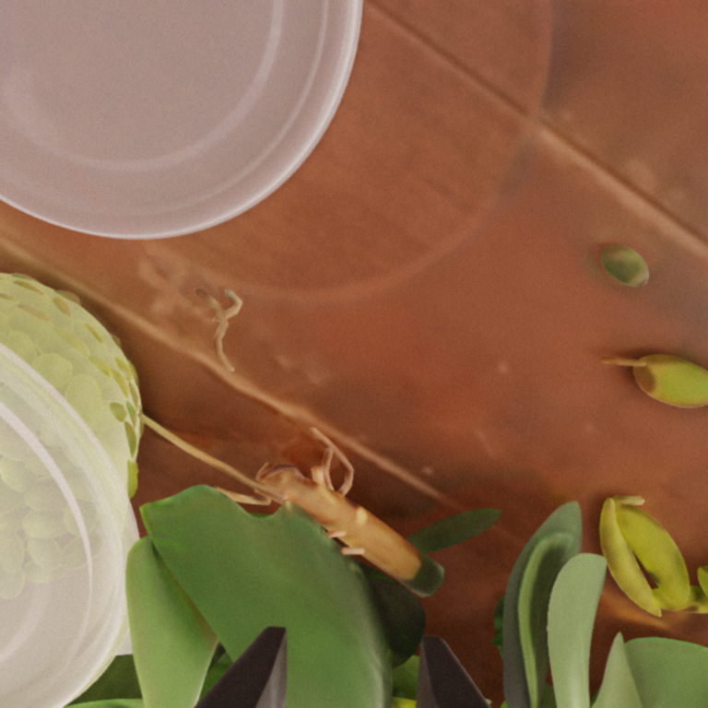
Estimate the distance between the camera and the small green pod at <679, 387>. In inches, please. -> 8.0
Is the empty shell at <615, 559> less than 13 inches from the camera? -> Yes.
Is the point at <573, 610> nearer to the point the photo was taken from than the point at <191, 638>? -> No.
